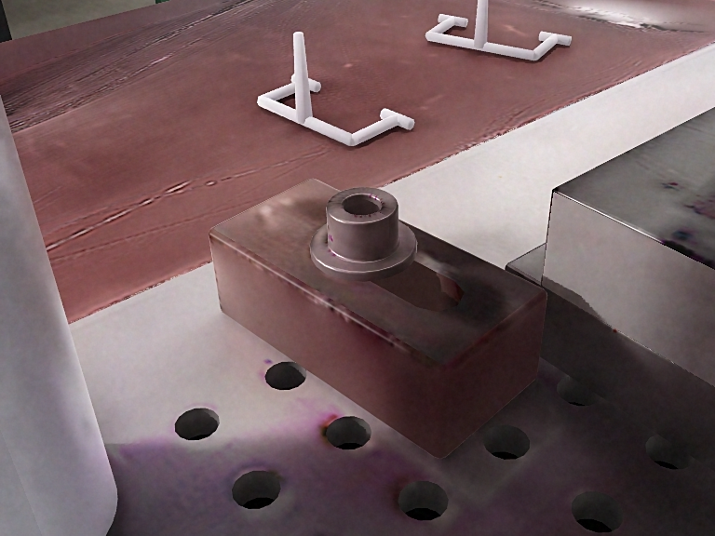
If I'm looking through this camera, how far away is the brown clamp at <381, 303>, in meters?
It's roughly 0.186 m from the lens.
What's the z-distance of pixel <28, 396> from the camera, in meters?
Depth: 0.140 m.
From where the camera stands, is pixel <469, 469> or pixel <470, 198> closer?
The nearer one is pixel <469, 469>.
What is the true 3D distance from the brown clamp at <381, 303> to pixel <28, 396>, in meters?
roughly 0.077 m
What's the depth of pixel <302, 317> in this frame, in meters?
The depth is 0.198 m.
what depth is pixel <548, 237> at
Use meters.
Somewhere near 0.191 m.
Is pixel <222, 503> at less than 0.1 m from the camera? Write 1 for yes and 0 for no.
0
